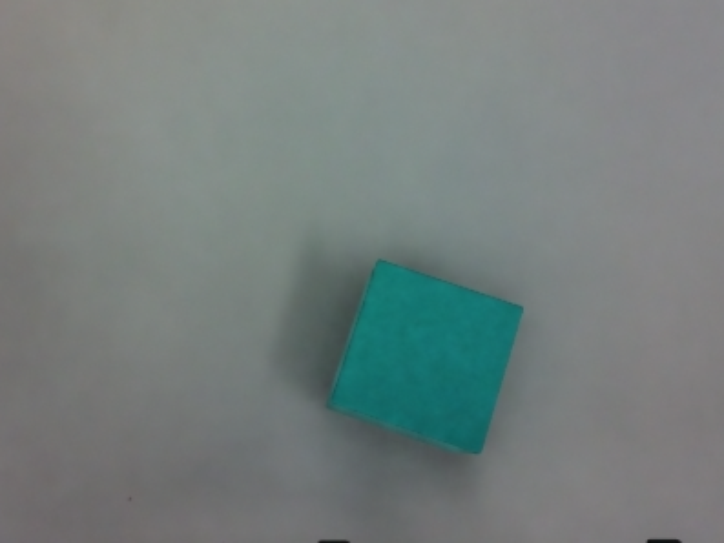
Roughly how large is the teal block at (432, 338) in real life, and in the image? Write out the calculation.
Physical size ≈ 4.4 cm
Edges: (401, 435), (451, 282)
Size in the image = √((451 - 401)² + (435 - 282)²) = 161 px
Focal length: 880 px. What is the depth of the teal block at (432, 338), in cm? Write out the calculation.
Distance from the camera = focal length · physical size / size in the image = 880 · 4.4 / 161 = 24.0 cm
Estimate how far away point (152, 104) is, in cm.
28.5
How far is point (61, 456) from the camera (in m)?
0.263
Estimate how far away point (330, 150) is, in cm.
28.0
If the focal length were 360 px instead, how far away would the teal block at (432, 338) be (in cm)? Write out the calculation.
Distance from the camera = focal length · physical size / size in the image = 360 · 4.4 / 161 = 9.8 cm
